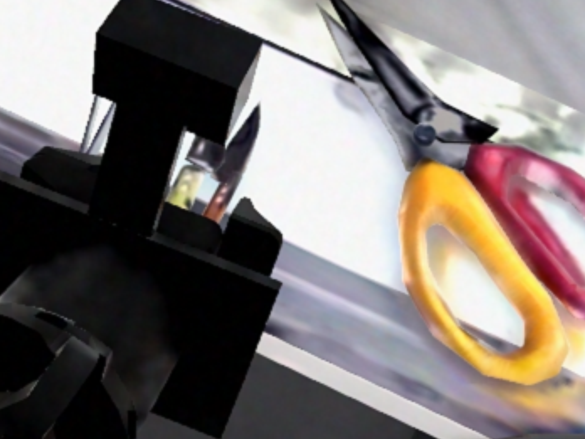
depth to the scissors at pixel (453, 147) (cm) ... 43.8
depth to point (88, 387) (cm) ... 24.2
depth to point (523, 153) (cm) ... 43.7
depth to point (548, 259) (cm) ... 41.5
depth to point (227, 199) (cm) ... 41.7
depth to point (214, 276) (cm) ... 29.8
point (525, 249) depth estimate (cm) ... 41.8
point (550, 135) distance from viewpoint (cm) ... 45.5
